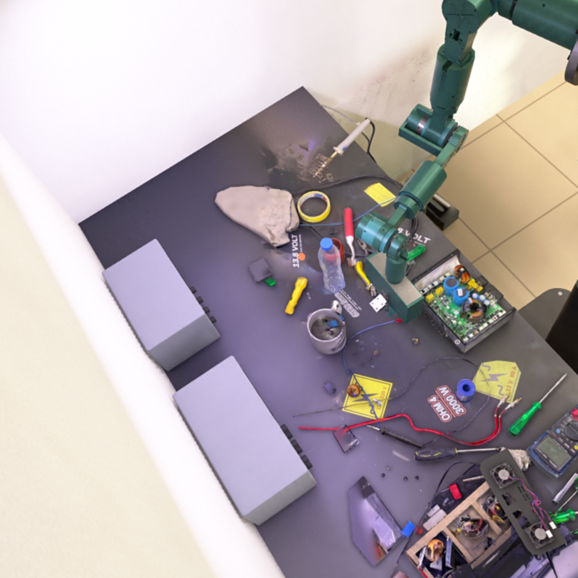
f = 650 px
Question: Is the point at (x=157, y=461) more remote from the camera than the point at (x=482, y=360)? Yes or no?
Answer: no

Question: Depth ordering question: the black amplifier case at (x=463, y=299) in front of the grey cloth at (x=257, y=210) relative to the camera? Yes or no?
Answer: yes

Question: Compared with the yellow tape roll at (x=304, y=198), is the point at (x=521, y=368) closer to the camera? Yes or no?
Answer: yes

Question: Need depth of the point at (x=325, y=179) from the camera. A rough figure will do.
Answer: 1.8 metres

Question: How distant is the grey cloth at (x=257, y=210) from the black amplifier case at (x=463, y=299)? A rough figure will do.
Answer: 0.6 metres

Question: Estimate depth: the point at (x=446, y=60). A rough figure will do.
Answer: 1.1 metres

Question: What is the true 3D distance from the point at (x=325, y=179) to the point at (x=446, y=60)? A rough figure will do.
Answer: 0.7 metres

